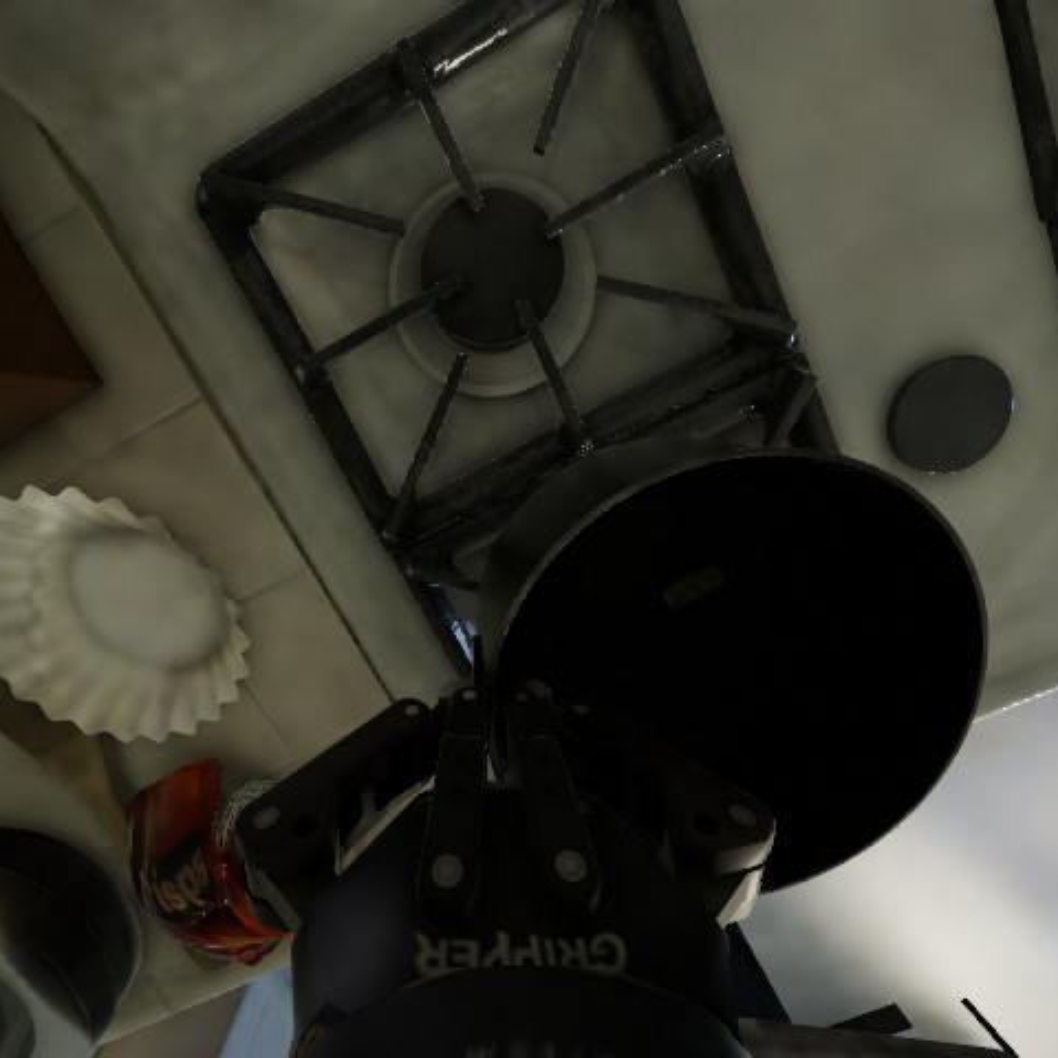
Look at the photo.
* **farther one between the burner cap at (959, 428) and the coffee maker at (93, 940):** The coffee maker.
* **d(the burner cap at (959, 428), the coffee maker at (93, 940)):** 0.622m.
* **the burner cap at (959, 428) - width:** 0.068m.
